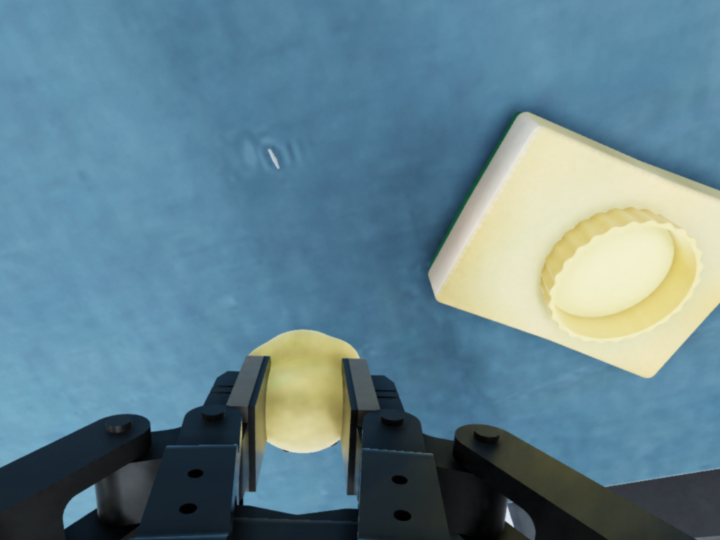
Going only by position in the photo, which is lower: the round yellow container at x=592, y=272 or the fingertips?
In the photo, the fingertips appear lower than the round yellow container at x=592, y=272.
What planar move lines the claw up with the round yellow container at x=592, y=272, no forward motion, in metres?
Needs 0.099 m right and 0.026 m up to point at the round yellow container at x=592, y=272.
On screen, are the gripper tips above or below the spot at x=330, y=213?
The gripper tips appear below the spot at x=330, y=213 in the image.
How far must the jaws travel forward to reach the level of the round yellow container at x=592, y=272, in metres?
Something like 0.051 m.
